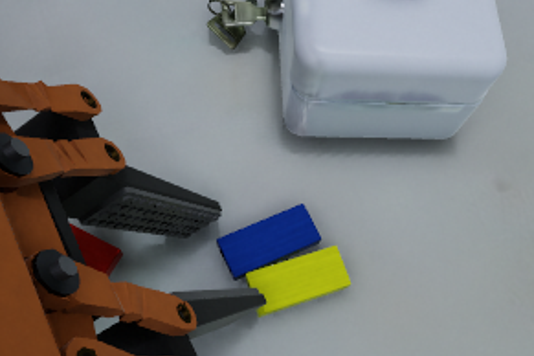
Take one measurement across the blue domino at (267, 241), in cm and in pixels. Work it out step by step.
Physical span ≈ 4.2 cm
Opposite edges: (225, 260), (311, 222)
Span in the image = √((311 - 225)² + (260 - 222)²) = 94 px
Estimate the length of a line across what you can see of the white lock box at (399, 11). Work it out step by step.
Physical span ≈ 10.4 cm
Opposite edges: (266, 11), (497, 11)
Span in the image = 497 - 266 = 231 px
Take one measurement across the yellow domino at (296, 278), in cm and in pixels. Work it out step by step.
Physical span ≈ 2.0 cm
Opposite edges: (290, 258), (305, 302)
Span in the image = √((305 - 290)² + (302 - 258)²) = 46 px
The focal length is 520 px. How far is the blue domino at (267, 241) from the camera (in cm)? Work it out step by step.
Distance from the camera = focal length × physical span / span in the image = 520 × 4.2 / 94 = 23.2 cm
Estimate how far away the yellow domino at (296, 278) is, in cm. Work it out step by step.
Distance from the camera = focal length × physical span / span in the image = 520 × 2.0 / 46 = 22.6 cm
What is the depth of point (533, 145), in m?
0.274
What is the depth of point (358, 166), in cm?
25.3
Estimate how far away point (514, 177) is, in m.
0.266
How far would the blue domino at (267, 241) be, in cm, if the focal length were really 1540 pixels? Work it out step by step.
Distance from the camera = focal length × physical span / span in the image = 1540 × 4.2 / 94 = 68.8 cm
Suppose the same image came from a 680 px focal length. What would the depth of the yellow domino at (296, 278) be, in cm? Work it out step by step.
Distance from the camera = focal length × physical span / span in the image = 680 × 2.0 / 46 = 29.6 cm
